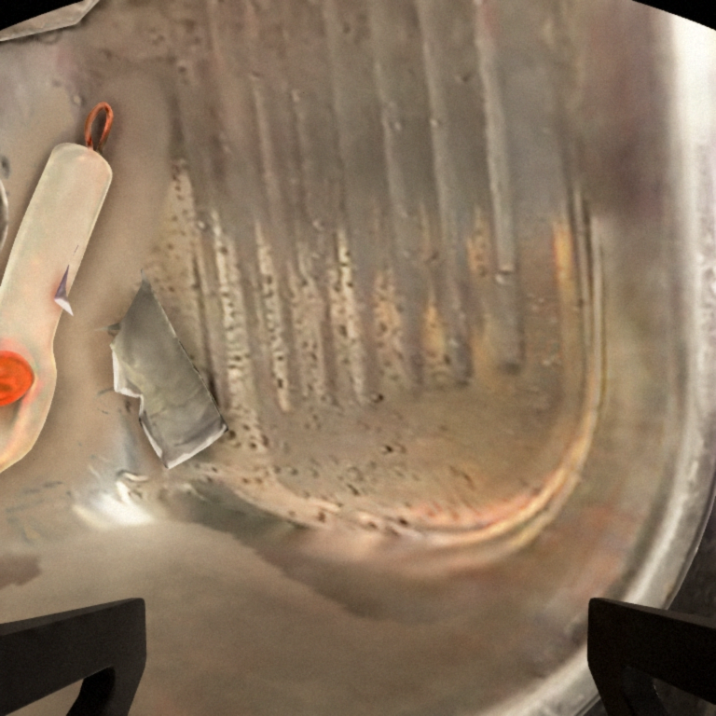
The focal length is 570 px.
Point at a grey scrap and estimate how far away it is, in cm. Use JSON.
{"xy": [150, 378], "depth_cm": 29.2}
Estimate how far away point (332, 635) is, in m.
0.225
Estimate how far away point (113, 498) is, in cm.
32.0
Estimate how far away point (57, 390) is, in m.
0.314
